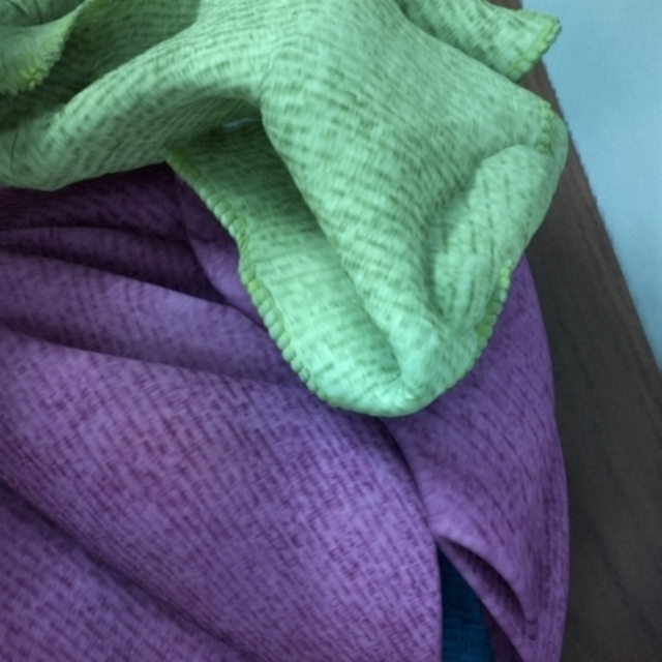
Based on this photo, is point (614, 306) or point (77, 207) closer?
point (77, 207)

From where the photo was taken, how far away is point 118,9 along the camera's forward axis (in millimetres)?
477

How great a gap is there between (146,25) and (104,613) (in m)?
0.152

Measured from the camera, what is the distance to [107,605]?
1.436 ft

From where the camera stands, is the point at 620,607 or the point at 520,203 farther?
the point at 620,607

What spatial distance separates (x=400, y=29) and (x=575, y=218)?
17.7 cm

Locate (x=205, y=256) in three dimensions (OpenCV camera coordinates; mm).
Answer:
(-30, -18, 458)

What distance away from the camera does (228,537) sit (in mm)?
423

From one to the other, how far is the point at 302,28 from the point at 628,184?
20.0 centimetres

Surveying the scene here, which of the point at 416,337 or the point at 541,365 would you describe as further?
the point at 541,365

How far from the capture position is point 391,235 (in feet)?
1.347

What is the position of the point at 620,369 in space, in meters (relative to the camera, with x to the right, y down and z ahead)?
(0.086, 0.012, 0.567)

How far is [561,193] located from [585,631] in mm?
155

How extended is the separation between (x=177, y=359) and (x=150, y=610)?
0.060 metres

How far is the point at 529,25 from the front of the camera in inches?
18.45

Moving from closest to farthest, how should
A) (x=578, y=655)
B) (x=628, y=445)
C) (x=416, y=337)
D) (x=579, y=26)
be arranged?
1. (x=416, y=337)
2. (x=578, y=655)
3. (x=628, y=445)
4. (x=579, y=26)

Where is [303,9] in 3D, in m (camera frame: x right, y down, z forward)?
(-0.006, -0.070, 0.417)

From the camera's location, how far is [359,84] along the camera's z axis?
41.2 centimetres

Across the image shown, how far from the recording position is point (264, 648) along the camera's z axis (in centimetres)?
43.2

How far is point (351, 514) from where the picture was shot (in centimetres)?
42.7

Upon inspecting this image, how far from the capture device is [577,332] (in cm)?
57.3

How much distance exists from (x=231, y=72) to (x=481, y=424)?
0.105 metres

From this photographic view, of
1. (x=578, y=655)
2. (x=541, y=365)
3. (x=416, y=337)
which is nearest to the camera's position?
(x=416, y=337)
